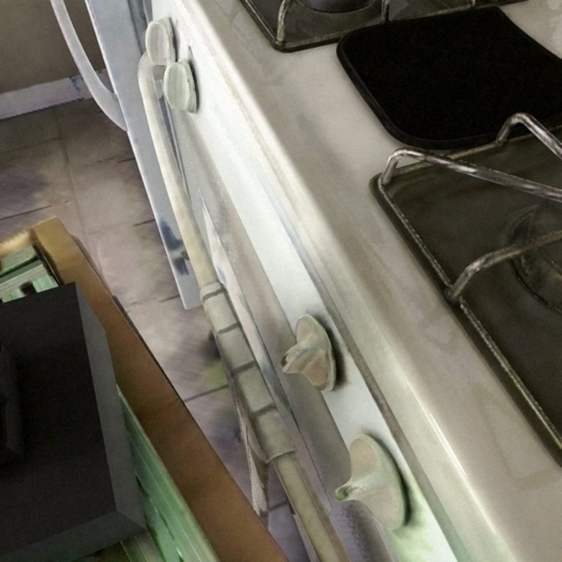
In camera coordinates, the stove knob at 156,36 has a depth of 21.8 inches.
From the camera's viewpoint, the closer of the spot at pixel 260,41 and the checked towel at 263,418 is the checked towel at 263,418.
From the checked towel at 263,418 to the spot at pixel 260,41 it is 13.2 inches.
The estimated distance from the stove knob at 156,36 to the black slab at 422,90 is 12.8 inches.
